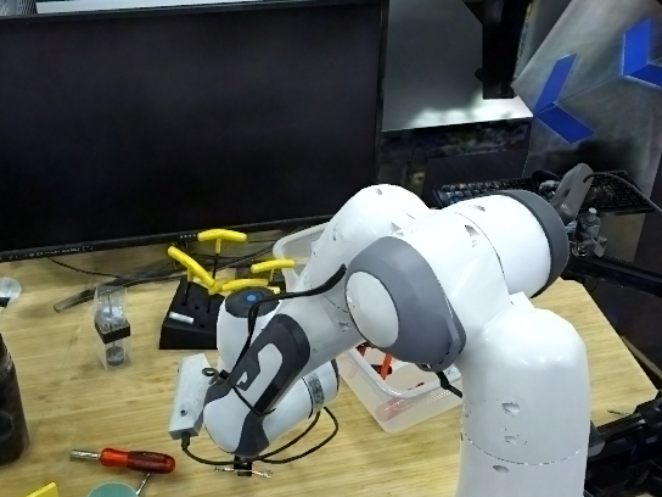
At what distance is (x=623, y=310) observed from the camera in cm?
290.7

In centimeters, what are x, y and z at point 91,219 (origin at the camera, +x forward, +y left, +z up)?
(158.1, 42.2, 5.1)

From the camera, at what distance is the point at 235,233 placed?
57.33 inches

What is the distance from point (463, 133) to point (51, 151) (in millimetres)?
1095

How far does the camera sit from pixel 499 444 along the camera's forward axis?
29.93 inches

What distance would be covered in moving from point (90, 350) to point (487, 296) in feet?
3.142

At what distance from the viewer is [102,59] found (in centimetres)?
145.4

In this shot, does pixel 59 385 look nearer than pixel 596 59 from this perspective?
Yes

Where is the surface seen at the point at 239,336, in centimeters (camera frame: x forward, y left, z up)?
(112.4, 11.5, -11.0)

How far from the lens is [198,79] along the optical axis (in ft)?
4.985

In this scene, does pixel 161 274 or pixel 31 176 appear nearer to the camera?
pixel 31 176

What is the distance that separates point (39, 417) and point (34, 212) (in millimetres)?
356

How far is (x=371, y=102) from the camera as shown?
5.373ft

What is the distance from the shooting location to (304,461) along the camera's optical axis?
1407 millimetres

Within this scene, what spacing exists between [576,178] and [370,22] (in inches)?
20.09

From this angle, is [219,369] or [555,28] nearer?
[219,369]

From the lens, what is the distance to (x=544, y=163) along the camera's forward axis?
2159 mm
